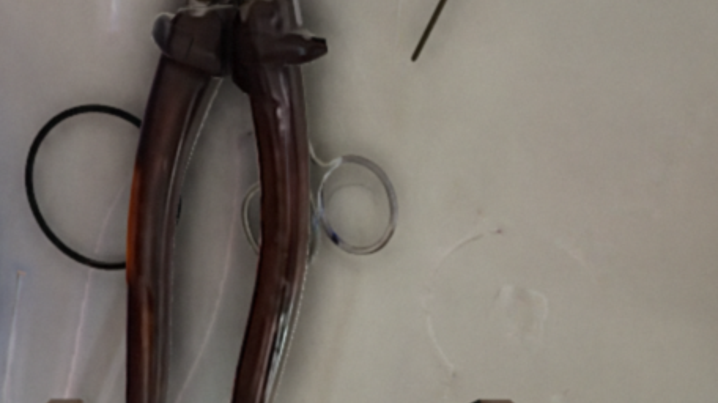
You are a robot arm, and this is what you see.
distance from camera to the thin black ring at pixel [88, 107]?
(1) 31.4 centimeters
(2) 54.4 centimeters
(3) 94.0 centimeters
Answer: 1
From the camera, how far is the spot at pixel [90, 282]?
(1) 10.6 centimeters
(2) 18.8 centimeters
(3) 33.3 centimeters
(4) 6.0 centimeters
Answer: 3
Estimate how far from the lens the small steel scissors at pixel [317, 170] is.
(1) 16.4 centimeters
(2) 30.2 centimeters
Answer: 2
In this picture, how far from the camera is the spot at pixel [550, 337]?
(1) 62.2 centimeters
(2) 30.4 centimeters
(3) 127.5 centimeters
(4) 261.1 centimeters
Answer: 2
Is the spot at pixel [293, 147] less than 11 centimeters from the camera?
(1) Yes
(2) No
Answer: 2
If I'm looking through this camera, how far away is the spot at pixel [606, 166]?
(1) 28.8 centimeters
(2) 17.6 centimeters
Answer: 1
Guess how far the spot at pixel [473, 232] is from the lens.
(1) 15.4 centimeters
(2) 30.1 centimeters
Answer: 2
